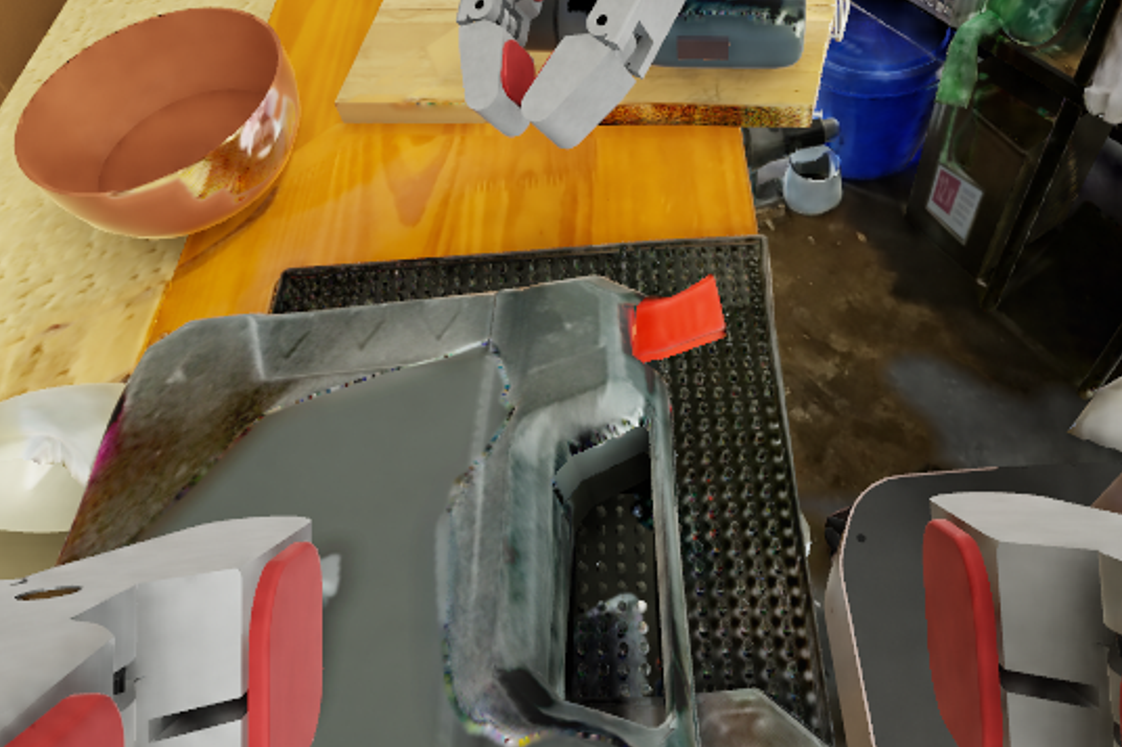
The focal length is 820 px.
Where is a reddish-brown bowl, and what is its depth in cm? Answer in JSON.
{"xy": [212, 124], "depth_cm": 61.7}
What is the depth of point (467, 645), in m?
0.266
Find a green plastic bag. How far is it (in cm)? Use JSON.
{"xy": [1022, 3], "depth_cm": 116.8}
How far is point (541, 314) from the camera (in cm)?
36.4
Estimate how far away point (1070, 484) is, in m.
1.144
